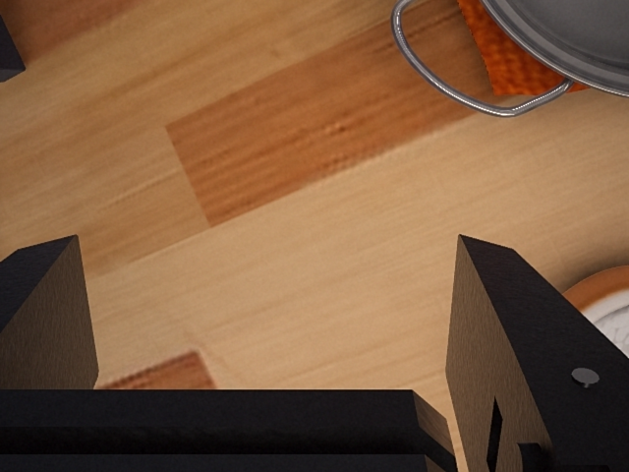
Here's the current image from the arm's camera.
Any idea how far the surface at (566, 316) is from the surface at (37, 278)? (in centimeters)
It comes to 6.6 cm.
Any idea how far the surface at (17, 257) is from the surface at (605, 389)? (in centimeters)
It comes to 7.6 cm.
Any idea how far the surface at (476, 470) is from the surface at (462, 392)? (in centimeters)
It comes to 1.2 cm.
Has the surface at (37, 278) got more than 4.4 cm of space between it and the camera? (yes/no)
yes
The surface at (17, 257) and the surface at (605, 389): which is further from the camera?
The surface at (17, 257).
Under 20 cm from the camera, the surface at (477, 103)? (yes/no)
yes
